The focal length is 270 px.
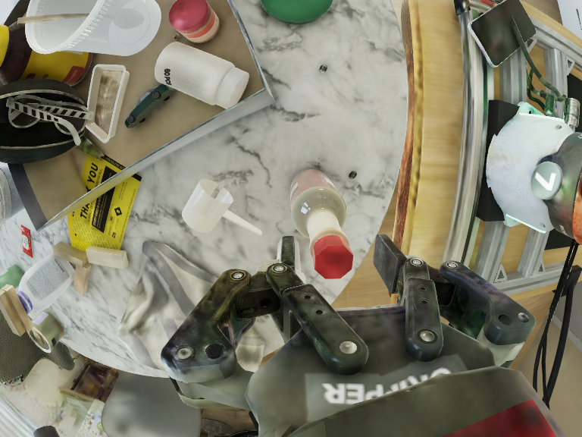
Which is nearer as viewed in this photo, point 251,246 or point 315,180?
point 315,180

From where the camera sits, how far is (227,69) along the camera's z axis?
23.1 cm

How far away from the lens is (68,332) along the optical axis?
42.7cm

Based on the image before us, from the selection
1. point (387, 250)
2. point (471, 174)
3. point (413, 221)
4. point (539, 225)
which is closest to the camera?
point (387, 250)

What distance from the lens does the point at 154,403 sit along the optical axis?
0.81 metres

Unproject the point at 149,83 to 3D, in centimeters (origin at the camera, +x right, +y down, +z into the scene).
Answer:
(-17.5, -16.7, 26.7)

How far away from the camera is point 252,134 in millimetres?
297

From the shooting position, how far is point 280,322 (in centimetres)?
11.5

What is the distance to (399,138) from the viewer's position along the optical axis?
29.8 cm

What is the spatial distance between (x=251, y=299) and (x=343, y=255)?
0.210 ft

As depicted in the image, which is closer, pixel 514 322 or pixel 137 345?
pixel 514 322

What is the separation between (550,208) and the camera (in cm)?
18.9

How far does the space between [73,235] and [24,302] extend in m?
0.14

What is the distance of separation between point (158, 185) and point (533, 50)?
2.122ft

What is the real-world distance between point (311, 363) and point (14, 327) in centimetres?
45.5

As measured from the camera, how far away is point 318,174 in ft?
0.91

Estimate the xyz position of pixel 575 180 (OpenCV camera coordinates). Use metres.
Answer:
(0.273, -0.037, 0.147)
